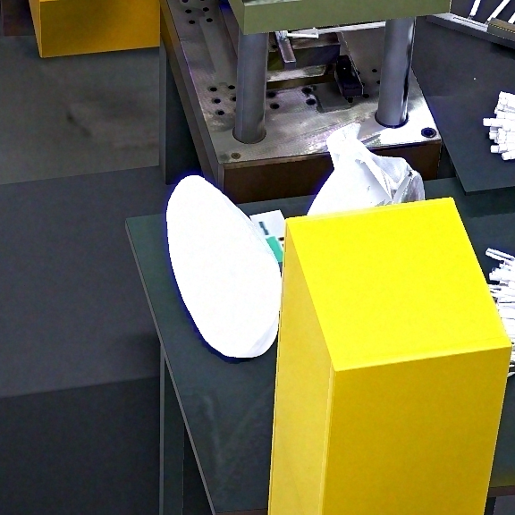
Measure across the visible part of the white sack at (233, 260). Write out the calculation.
Physical size ≈ 13.8 cm
Edges: (178, 288), (268, 243)
Size in the image = √((268 − 178)² + (288 − 243)²) = 101 px
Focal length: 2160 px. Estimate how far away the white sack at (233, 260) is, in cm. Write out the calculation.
Distance from the camera = focal length × physical size / size in the image = 2160 × 13.8 / 101 = 295.1 cm
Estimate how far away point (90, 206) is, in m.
3.439
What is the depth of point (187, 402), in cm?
268.7
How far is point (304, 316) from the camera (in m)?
1.936
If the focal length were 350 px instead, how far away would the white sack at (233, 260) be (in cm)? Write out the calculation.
Distance from the camera = focal length × physical size / size in the image = 350 × 13.8 / 101 = 47.8 cm
